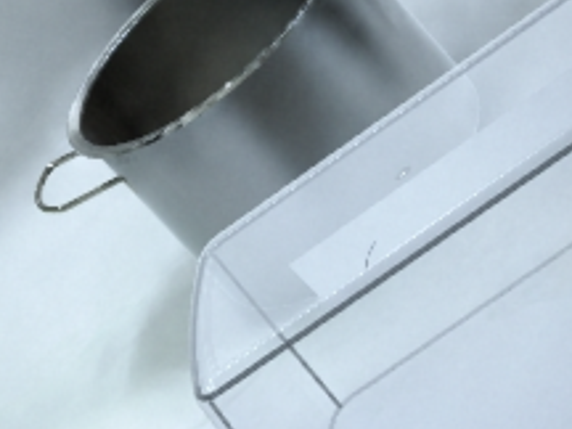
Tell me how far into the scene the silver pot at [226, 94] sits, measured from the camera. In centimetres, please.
125 cm
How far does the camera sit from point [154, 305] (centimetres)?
136 cm
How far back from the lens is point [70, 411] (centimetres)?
134 cm
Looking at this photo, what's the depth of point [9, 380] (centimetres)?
139 cm
